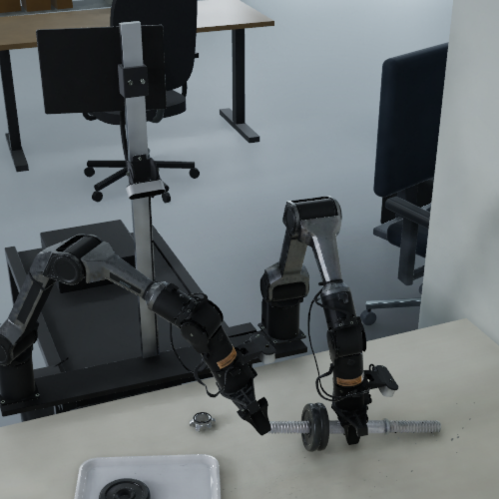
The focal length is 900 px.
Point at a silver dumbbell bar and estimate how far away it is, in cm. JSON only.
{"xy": [426, 426], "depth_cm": 178.7}
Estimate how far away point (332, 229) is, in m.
1.699
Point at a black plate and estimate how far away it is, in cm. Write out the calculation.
Position in the image: (137, 494)
Opposite edges: (99, 497), (150, 497)
Apparent size = 150 − 99 = 51 px
True size ≈ 9.3 cm
Distance from the camera = focal length × true size ÷ apparent size = 900 × 9.3 ÷ 51 = 164.1 cm
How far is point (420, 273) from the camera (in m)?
3.318
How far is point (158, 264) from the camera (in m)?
2.446
